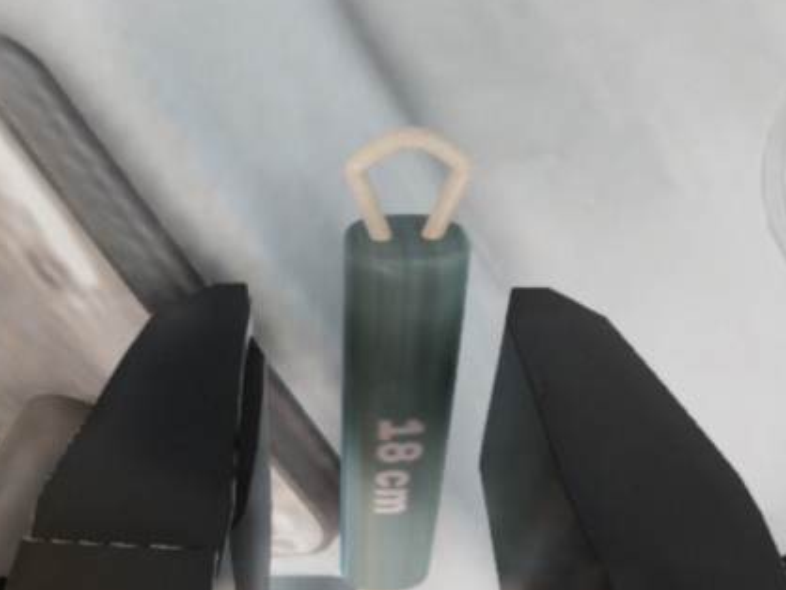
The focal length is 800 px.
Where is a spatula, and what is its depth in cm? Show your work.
Pixel: (414, 352)
Opposite edges: (342, 380), (454, 395)
Size in the image = sqrt((454 - 342)^2 + (395 - 380)^2) = 113 px
Actual size: about 1.3 cm
Distance = focal length * actual size / size in the image = 800 * 1.3 / 113 = 9.2 cm
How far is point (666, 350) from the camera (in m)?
0.153
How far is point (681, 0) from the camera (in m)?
0.111
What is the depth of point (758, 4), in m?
0.106
